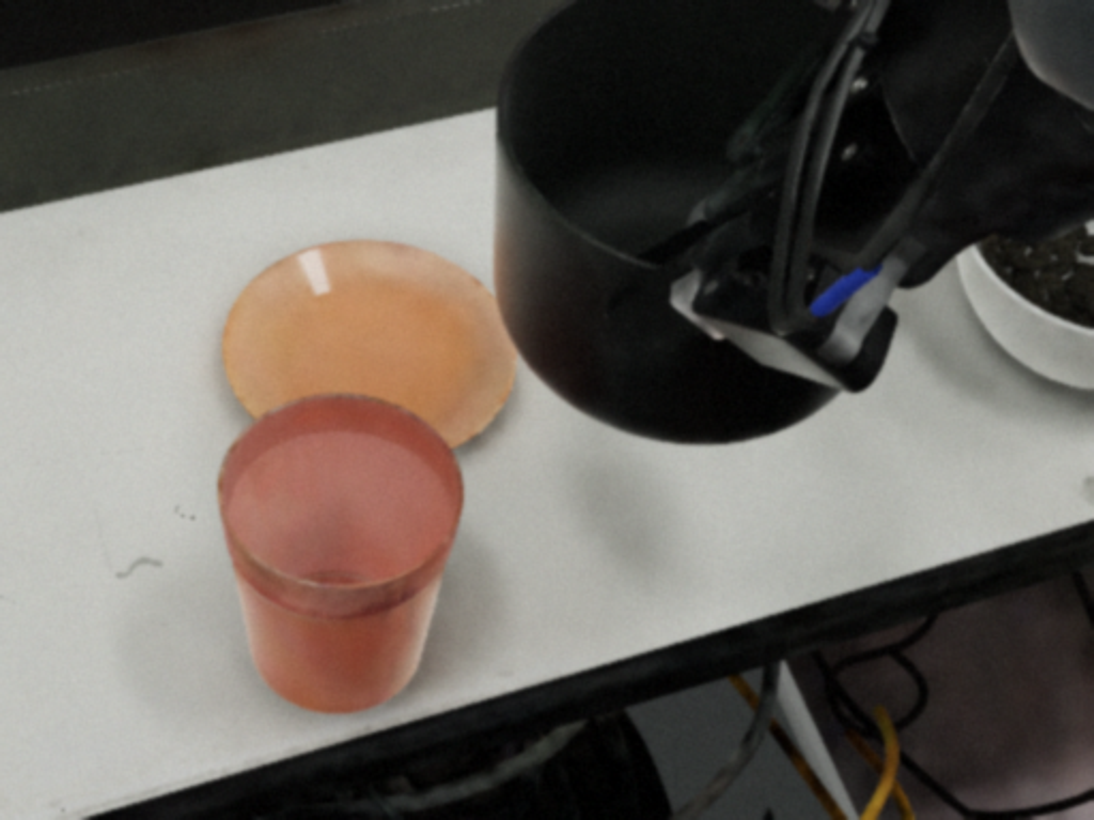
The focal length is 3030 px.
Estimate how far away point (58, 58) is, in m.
1.04
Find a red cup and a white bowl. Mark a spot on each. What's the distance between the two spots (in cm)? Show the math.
Red cup: at (319, 613), depth ~ 91.5 cm
White bowl: at (1065, 351), depth ~ 104.5 cm
Offset in the image plane ~ 26.1 cm
Depth offset = 104.5 - 91.5 = 13.0 cm
Straight-line distance = sqrt(offset in the image plane**2 + depth offset**2) = sqrt(26.1**2 + 13.0**2) = 29.2 cm
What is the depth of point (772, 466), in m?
1.05
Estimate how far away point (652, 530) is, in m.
1.03
